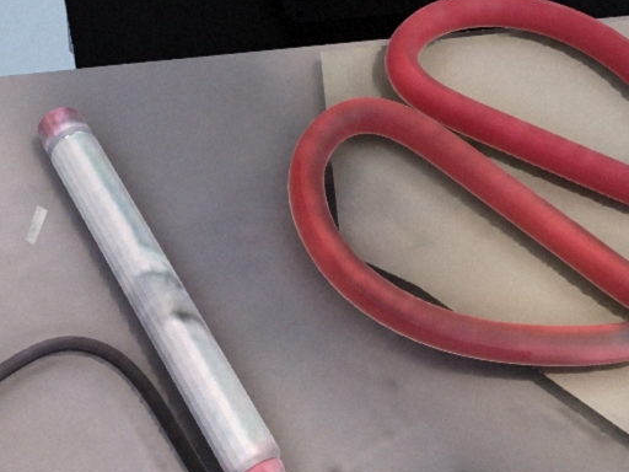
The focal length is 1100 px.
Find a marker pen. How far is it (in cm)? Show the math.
Pixel: (192, 342)
Endpoints: (175, 383), (224, 355)
Size in pixels = √((224 - 175)² + (383 - 355)²) = 56 px
Actual size ≈ 1.2 cm
Distance from the camera = focal length · actual size / size in pixels = 1100 · 1.2 / 56 = 23.6 cm
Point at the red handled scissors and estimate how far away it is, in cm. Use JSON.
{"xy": [616, 280], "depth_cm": 24.3}
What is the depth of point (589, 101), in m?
0.284
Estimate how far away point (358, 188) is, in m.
0.263
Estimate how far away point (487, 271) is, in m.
0.252
